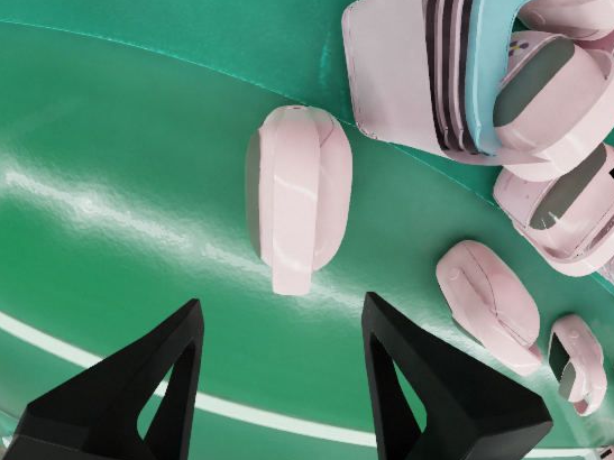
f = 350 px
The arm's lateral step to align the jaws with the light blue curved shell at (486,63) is 116 millimeters to the right.
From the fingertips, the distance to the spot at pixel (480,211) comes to 263 millimeters.
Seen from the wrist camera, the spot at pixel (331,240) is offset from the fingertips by 30 millimeters to the right.
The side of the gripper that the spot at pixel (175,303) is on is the left.
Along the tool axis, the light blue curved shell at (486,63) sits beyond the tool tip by 98 millimeters.
